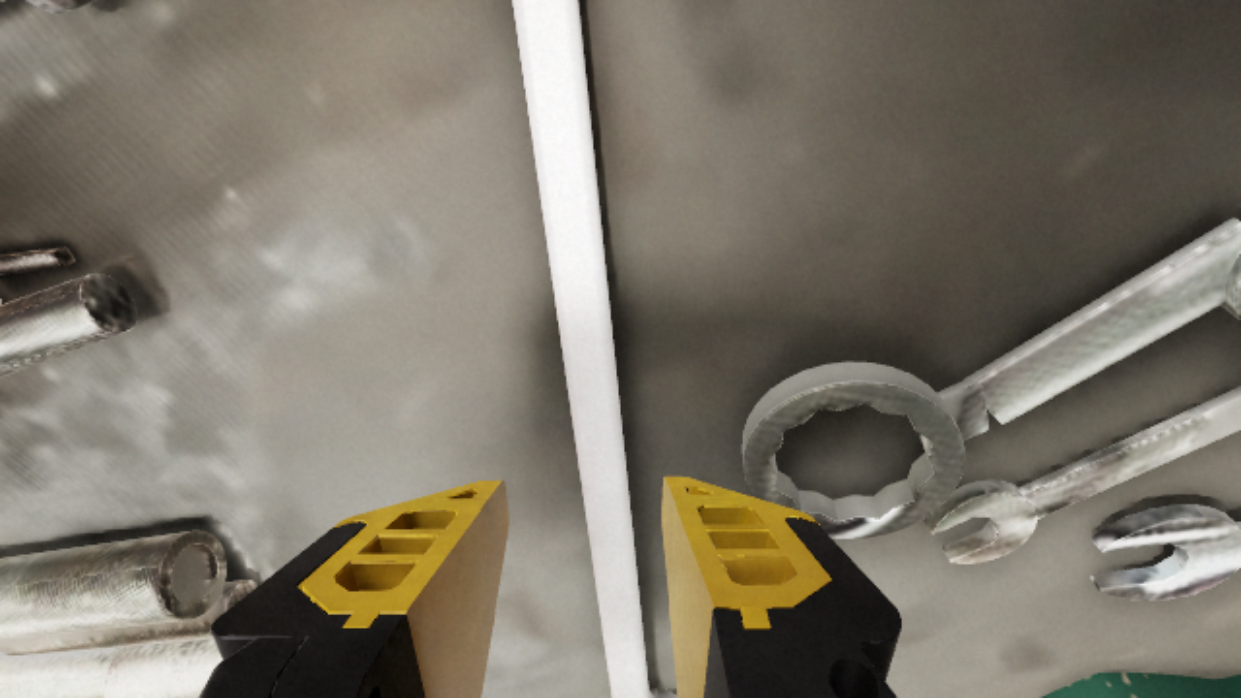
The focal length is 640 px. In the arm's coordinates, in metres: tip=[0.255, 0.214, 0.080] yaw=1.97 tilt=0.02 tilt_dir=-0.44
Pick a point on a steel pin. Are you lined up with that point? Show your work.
Steel pin: pixel (88, 582)
Where the gripper would land: (596, 396)
Error right in the picture ≈ -0.171 m
Error up in the picture ≈ -0.068 m
Picture right, in the arm's axes = (cos(yaw), sin(yaw)) = (cos(1.97), sin(1.97)) = (-0.389, 0.921)
Picture up, in the arm's axes = (-sin(yaw), cos(yaw)) = (-0.921, -0.389)
Move = error right * picture right + error up * picture up = -0.171 * (-0.389, 0.921) + (-0.068) * (-0.921, -0.389) = (0.129, -0.131) m
New position = tip + move = (0.255, 0.214) + (0.129, -0.131) = (0.384, 0.083) m
Distance to move = sqrt(0.129^2 + (-0.131)^2) = 0.184 m
Lined up (within 0.02 m)? 0.184 >= 0.02, so no
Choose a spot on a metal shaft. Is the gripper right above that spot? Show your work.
Metal shaft: pixel (86, 317)
Where the gripper would land: (596, 396)
Error right in the picture ≈ -0.135 m
Error up in the picture ≈ 0.030 m
Picture right, in the arm's axes = (cos(yaw), sin(yaw)) = (cos(1.97), sin(1.97)) = (-0.389, 0.921)
Picture up, in the arm's axes = (-sin(yaw), cos(yaw)) = (-0.921, -0.389)
Move = error right * picture right + error up * picture up = -0.135 * (-0.389, 0.921) + 0.030 * (-0.921, -0.389) = (0.025, -0.136) m
New position = tip + move = (0.255, 0.214) + (0.025, -0.136) = (0.280, 0.078) m
Distance to move = sqrt(0.025^2 + (-0.136)^2) = 0.138 m
Lined up (within 0.02 m)? 0.138 >= 0.02, so no
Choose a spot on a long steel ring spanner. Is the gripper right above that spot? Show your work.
Long steel ring spanner: pixel (553, 39)
Where the gripper would land: (596, 396)
Error right in the picture ≈ -0.008 m
Error up in the picture ≈ 0.096 m
Picture right, in the arm's axes = (cos(yaw), sin(yaw)) = (cos(1.97), sin(1.97)) = (-0.389, 0.921)
Picture up, in the arm's axes = (-sin(yaw), cos(yaw)) = (-0.921, -0.389)
Move = error right * picture right + error up * picture up = -0.008 * (-0.389, 0.921) + 0.096 * (-0.921, -0.389) = (-0.085, -0.045) m
New position = tip + move = (0.255, 0.214) + (-0.085, -0.045) = (0.170, 0.169) m
Distance to move = sqrt((-0.085)^2 + (-0.045)^2) = 0.096 m
Lined up (within 0.02 m)? 0.096 >= 0.02, so no
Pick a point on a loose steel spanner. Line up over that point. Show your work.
Loose steel spanner: pixel (1203, 561)
Where the gripper would land: (596, 396)
Error right in the picture ≈ 0.208 m
Error up in the picture ≈ -0.065 m
Picture right, in the arm's axes = (cos(yaw), sin(yaw)) = (cos(1.97), sin(1.97)) = (-0.389, 0.921)
Picture up, in the arm's axes = (-sin(yaw), cos(yaw)) = (-0.921, -0.389)
Move = error right * picture right + error up * picture up = 0.208 * (-0.389, 0.921) + (-0.065) * (-0.921, -0.389) = (-0.021, 0.217) m
New position = tip + move = (0.255, 0.214) + (-0.021, 0.217) = (0.234, 0.431) m
Distance to move = sqrt((-0.021)^2 + 0.217^2) = 0.218 m
Lined up before moving (within 0.02 m)? 0.218 >= 0.02, so no
